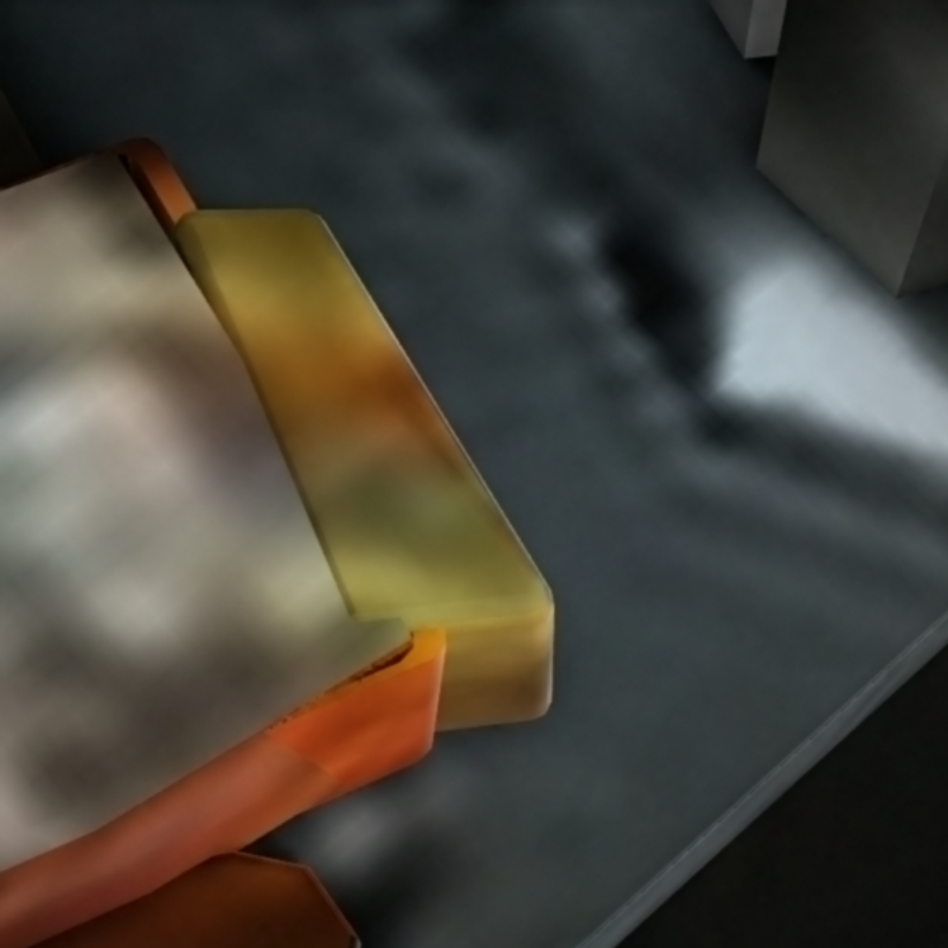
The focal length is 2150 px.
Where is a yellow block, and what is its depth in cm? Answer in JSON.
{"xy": [284, 319], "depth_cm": 35.1}
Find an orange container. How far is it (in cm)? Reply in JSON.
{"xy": [367, 737], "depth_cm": 35.9}
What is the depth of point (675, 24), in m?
0.445
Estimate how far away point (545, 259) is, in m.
0.426
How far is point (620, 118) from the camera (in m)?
0.437
